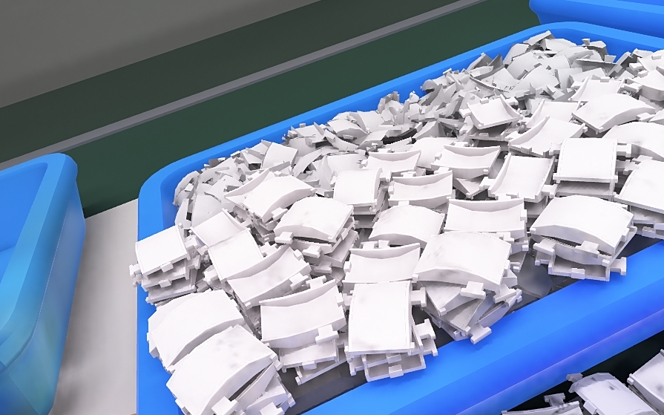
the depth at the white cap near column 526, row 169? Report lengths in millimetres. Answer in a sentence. The camera is separated from the white cap near column 526, row 169 by 220 millimeters.
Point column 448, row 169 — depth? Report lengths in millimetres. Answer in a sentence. The image puts point column 448, row 169 at a depth of 245 millimeters.
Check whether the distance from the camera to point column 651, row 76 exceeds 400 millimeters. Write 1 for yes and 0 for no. 0
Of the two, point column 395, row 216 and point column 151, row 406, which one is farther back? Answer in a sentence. Of the two, point column 395, row 216 and point column 151, row 406, the farther is point column 395, row 216.
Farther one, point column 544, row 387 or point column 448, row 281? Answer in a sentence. Between point column 544, row 387 and point column 448, row 281, the object deeper in the scene is point column 544, row 387.
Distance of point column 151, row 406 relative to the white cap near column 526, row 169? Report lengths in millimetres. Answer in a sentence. The vector from the white cap near column 526, row 169 to point column 151, row 406 has a length of 186 millimeters.
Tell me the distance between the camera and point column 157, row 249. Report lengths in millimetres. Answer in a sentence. In camera coordinates, point column 157, row 249 has a depth of 221 millimeters.
